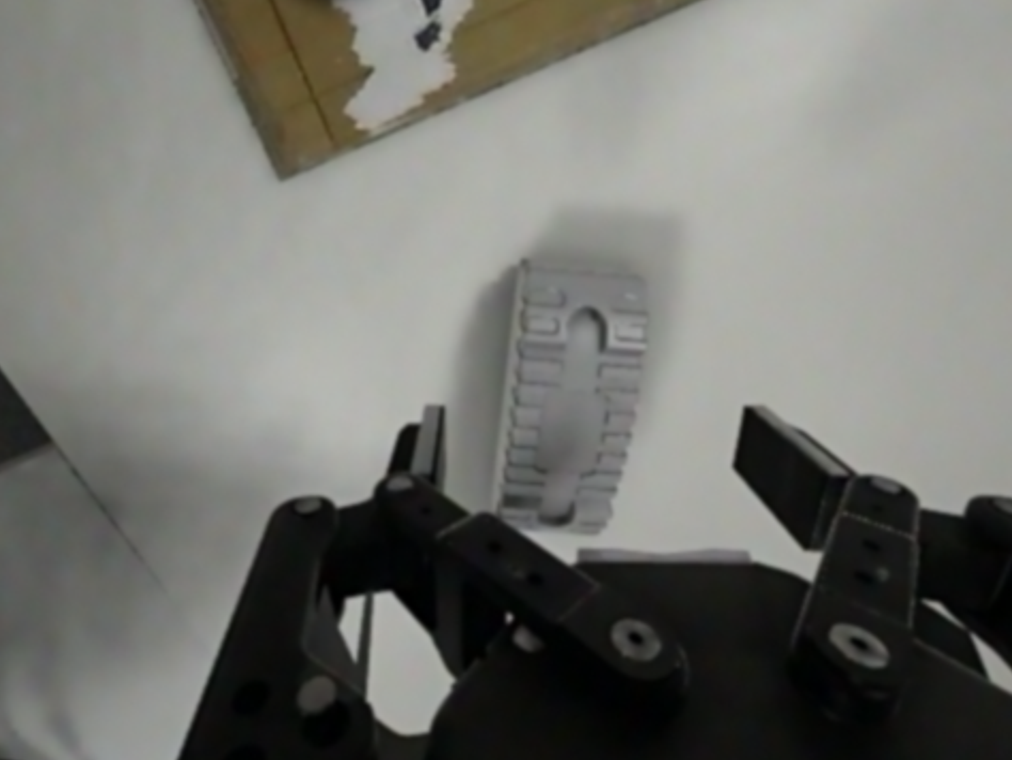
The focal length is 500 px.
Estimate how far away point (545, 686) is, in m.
0.068
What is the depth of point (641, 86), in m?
0.223
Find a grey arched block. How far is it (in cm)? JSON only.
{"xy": [592, 331], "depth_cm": 21.7}
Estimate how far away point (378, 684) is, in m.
0.345
